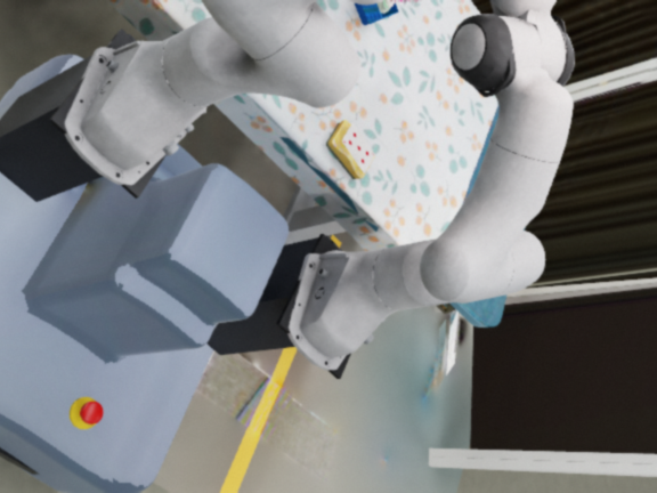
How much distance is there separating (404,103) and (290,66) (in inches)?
29.49

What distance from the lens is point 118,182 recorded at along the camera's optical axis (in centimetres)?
133.8

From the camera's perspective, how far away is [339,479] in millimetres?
2570

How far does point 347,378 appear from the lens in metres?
2.655

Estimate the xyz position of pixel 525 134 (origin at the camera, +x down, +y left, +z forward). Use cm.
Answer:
(-16.3, -28.5, 127.6)

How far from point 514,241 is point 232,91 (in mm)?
471

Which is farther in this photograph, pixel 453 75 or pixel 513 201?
pixel 453 75

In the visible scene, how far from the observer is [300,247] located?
1.680m

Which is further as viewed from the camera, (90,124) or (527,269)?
(527,269)

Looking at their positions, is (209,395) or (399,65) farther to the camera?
(209,395)

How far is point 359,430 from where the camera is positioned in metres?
2.658

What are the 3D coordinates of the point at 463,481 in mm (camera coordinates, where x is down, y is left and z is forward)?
(787, -454, 2963)

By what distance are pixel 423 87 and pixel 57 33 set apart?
901 mm

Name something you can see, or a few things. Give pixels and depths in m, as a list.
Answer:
- yellow sponge (337, 134): 1.666 m

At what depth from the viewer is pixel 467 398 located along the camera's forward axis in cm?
304.3

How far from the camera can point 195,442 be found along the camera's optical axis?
2248 mm

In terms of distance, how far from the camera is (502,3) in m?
1.319

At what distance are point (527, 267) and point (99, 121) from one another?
2.243 ft
